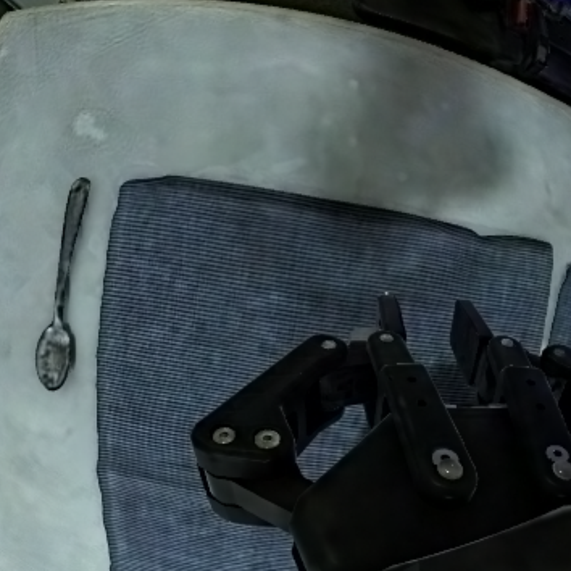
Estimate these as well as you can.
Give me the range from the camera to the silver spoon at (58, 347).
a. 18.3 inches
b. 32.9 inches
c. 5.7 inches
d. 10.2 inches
d. 10.2 inches
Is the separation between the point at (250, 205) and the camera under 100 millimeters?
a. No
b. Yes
a. No
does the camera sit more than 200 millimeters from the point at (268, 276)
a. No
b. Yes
b. Yes
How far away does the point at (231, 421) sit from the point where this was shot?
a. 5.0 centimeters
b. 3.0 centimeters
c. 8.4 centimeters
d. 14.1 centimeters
c. 8.4 centimeters
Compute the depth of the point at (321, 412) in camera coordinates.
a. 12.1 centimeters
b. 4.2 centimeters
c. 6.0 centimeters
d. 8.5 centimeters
a. 12.1 centimeters
